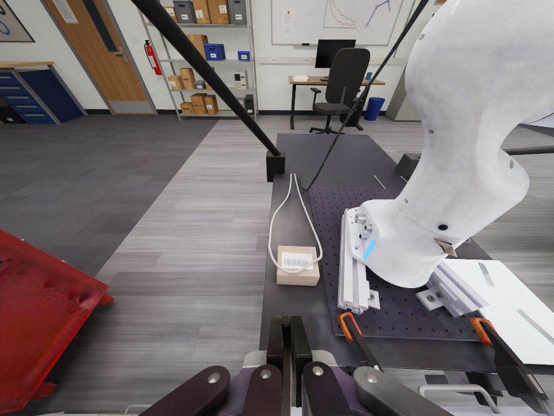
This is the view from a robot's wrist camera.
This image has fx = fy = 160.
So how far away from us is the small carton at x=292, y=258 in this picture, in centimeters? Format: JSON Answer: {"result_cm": 37}
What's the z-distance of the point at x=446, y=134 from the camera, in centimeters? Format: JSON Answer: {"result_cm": 18}
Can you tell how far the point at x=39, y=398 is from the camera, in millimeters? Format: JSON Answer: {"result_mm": 685}
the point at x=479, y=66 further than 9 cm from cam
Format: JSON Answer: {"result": true}
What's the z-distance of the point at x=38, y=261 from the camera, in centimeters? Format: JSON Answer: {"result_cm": 64}
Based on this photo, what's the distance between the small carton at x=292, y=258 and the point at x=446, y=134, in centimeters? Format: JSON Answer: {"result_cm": 32}
